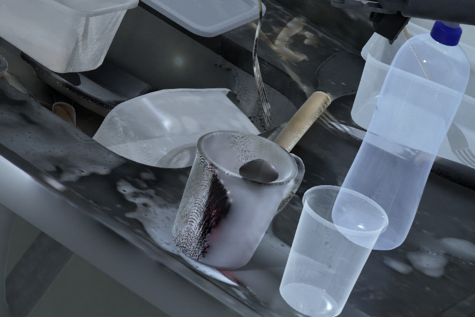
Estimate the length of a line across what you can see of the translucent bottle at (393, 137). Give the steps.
True size ≈ 6.5 cm
Edge pixels: (368, 127), (436, 155)
Size in the image = √((436 − 368)² + (155 − 127)²) = 74 px
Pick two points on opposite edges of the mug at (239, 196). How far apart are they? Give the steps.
True size ≈ 11.9 cm
Edge pixels: (219, 268), (257, 135)
Size in the image = √((257 − 219)² + (268 − 135)²) = 138 px
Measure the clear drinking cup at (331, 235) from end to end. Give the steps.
True size ≈ 11.2 cm
Edge pixels: (292, 307), (356, 191)
Size in the image = √((356 − 292)² + (307 − 191)²) = 132 px
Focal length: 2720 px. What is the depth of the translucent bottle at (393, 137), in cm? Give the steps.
Distance = focal length × true size / size in the image = 2720 × 6.5 / 74 = 238.9 cm
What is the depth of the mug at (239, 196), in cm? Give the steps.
Distance = focal length × true size / size in the image = 2720 × 11.9 / 138 = 234.6 cm
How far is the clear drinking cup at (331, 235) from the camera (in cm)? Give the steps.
Distance = focal length × true size / size in the image = 2720 × 11.2 / 132 = 230.8 cm
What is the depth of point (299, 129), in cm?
253.9
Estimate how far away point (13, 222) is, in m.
2.721
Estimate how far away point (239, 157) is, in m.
2.337
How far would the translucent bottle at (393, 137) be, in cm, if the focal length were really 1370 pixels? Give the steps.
Distance = focal length × true size / size in the image = 1370 × 6.5 / 74 = 120.3 cm
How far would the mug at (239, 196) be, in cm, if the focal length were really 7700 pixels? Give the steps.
Distance = focal length × true size / size in the image = 7700 × 11.9 / 138 = 664.0 cm
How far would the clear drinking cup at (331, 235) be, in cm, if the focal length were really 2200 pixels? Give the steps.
Distance = focal length × true size / size in the image = 2200 × 11.2 / 132 = 186.7 cm
